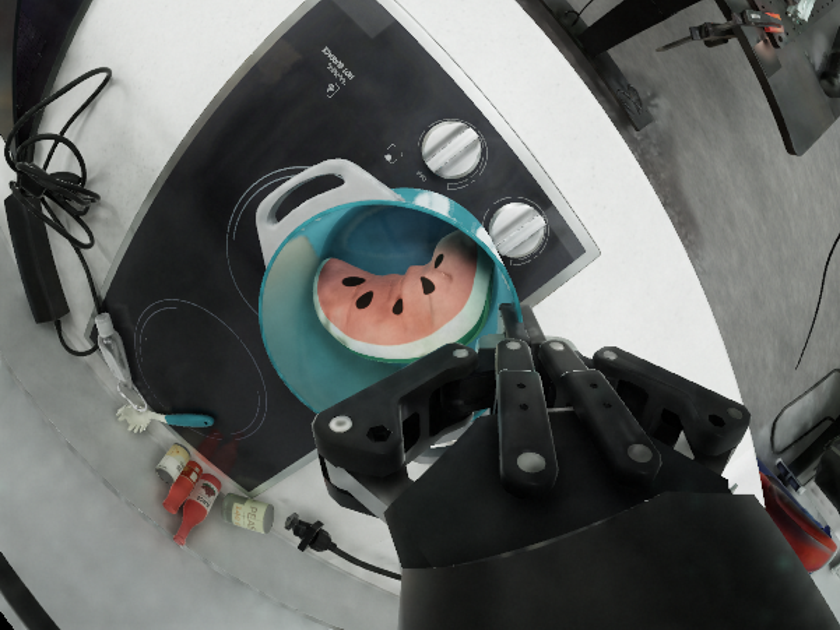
Quick check: fingertips to the small cylindrical container at 171,474, along the approach axis, how far? In cm, please. Number only.
Answer:
7.1
to get to the coiled black power cable at 32,187, which way does the gripper go and how far on each axis
In cm, please. Number only. Count right and down and forward as positive.
Answer:
[-42.9, -10.0, 6.1]
Please report the up or down distance, in the wrist camera image, between the gripper's pointing line and the stove knob at 506,235. In cm, please. Number only. Count down as positive.
Answer:
-1.8
I need the offset from my fingertips to the tall red sauce bottle at 206,495 along my own left/right, up/down and forward/back axes. In cm, please. Number only. Positive means right and down and forward.
Answer:
[-33.0, 28.9, 8.3]
How far in front of the tool tip does the stove knob at 506,235 sit along the approach axis, ignoring sideways offset? In cm, please. Number only.
Answer:
10.4
How big is the sideways gap from the hand to the small cylindrical container at 171,474, and which way? In cm, please. Number only. Count right as positive.
Answer:
-35.8
